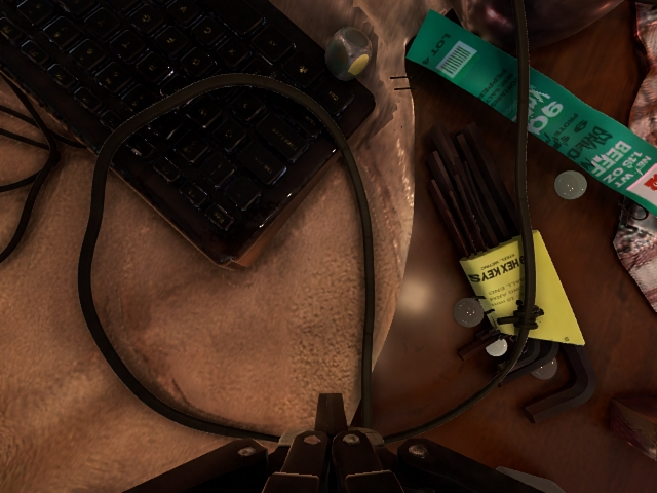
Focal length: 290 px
**Which is nearer to the camera, would you say: the black usb cable at (x=28, y=205) or the translucent disc at (x=568, y=179)?
[a] the black usb cable
[b] the translucent disc**
a

**Does the camera see the point at (x=326, y=411) from a shorter distance than the colour die at (x=351, y=46)?
[a] Yes
[b] No**
a

**is the point at (x=554, y=384) closer than 40 cm to the camera
[a] No
[b] Yes**
b

**Estimate the distance between the camera and the point at (x=498, y=312).
[a] 31 cm
[b] 17 cm
[c] 9 cm**
b

**I'd like to know which is nearer the camera: the point at (x=105, y=447) or the point at (x=607, y=285).
[a] the point at (x=105, y=447)
[b] the point at (x=607, y=285)**
a

